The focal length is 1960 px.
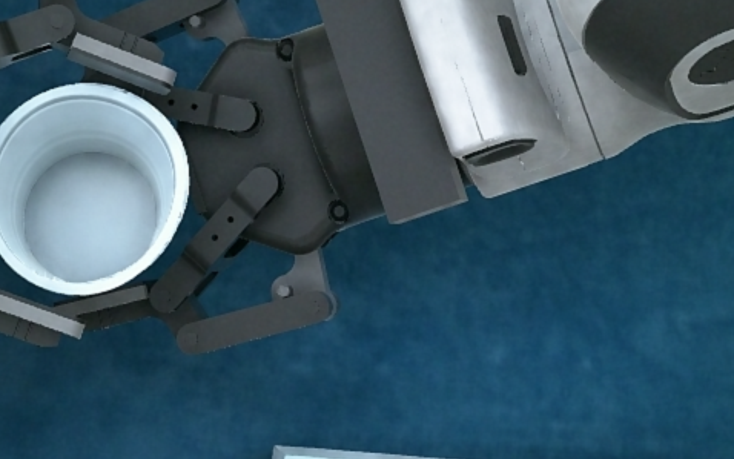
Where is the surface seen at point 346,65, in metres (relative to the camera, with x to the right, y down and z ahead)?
(-0.007, -0.055, 0.655)

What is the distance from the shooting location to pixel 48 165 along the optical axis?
0.758 meters

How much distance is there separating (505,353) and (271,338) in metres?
0.103

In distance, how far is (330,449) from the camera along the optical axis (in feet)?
2.782

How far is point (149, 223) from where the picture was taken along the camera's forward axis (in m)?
0.761

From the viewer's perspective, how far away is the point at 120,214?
761 mm

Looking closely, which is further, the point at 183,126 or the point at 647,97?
the point at 183,126

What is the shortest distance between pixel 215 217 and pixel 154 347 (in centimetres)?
13.7

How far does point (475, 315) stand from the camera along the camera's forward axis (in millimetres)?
860

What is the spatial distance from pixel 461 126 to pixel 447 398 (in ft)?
0.790

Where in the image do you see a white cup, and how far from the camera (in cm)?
[69,169], 76.2 cm

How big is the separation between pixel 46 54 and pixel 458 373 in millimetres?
227

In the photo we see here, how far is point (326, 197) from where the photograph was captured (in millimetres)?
723

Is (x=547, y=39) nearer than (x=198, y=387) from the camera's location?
Yes

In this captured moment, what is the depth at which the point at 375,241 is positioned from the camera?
85.8 cm

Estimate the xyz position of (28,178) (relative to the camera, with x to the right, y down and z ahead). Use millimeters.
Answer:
(-129, -19, 748)

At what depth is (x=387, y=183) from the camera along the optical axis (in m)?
0.652

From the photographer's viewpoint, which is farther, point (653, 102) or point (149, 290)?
point (149, 290)
